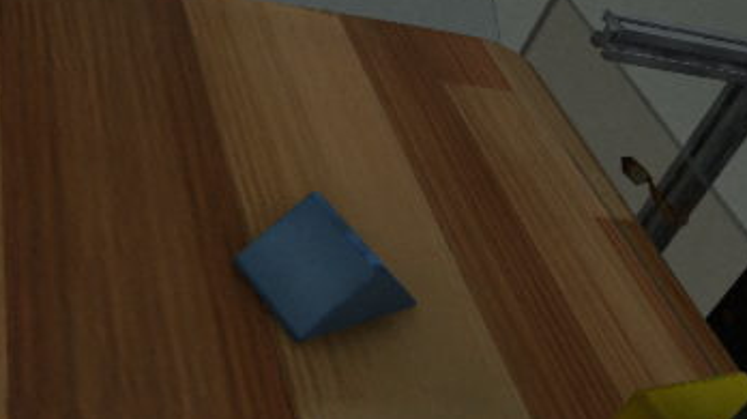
Give your best guess for how wide the blue wedge block at (295, 261) is. Answer in meters. To fit around the blue wedge block at (295, 261), the fingers should spread 0.027 meters.
Depth to the blue wedge block at (295, 261), please. Answer in meters. The z-distance from the camera to the blue wedge block at (295, 261) is 0.229 meters.
